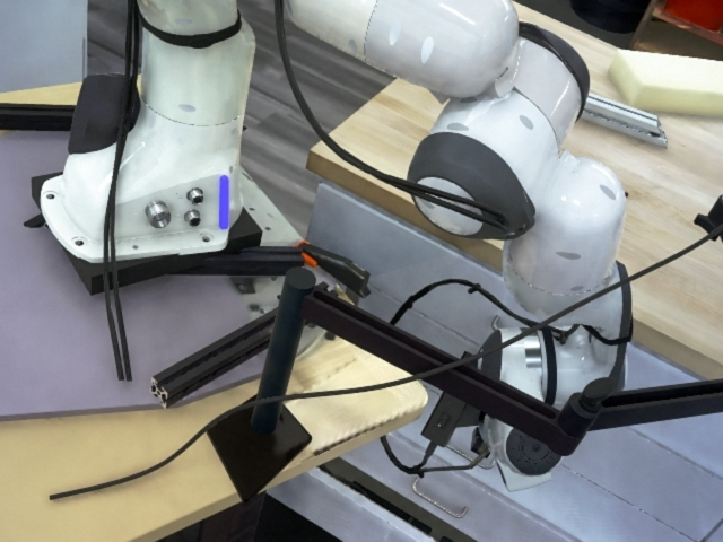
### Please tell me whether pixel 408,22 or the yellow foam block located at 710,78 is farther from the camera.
The yellow foam block located at 710,78.

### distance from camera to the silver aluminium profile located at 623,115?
1.52 m.

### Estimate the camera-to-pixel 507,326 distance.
1.29 m.

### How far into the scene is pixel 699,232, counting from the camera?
1.37 m.

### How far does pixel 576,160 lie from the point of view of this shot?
0.78 m.

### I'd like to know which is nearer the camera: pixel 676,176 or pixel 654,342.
Pixel 654,342.

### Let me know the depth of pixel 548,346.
1.04 m.

